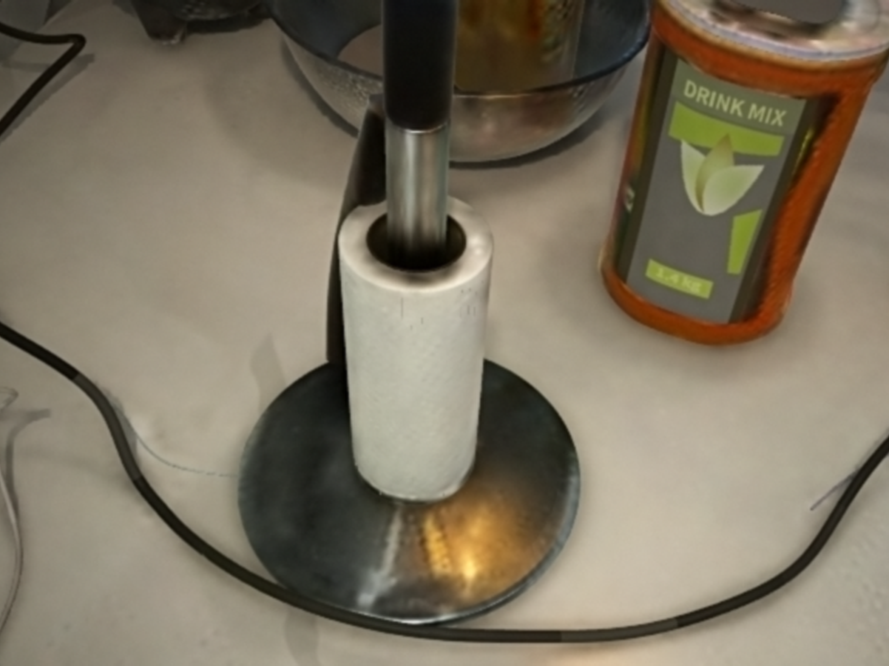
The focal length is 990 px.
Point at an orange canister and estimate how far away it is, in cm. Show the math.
Location: (713, 116)
Edges: (628, 137), (834, 179)
Apparent span = √((834 - 628)² + (179 - 137)²) = 210 px
Real span ≈ 12.3 cm
Depth = focal length · real span / apparent span = 990 · 12.3 / 210 = 58.0 cm
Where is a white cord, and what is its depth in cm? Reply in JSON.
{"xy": [19, 543], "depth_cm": 49.2}
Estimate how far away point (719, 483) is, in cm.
57.0
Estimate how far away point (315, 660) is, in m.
0.471
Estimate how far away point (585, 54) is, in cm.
82.4
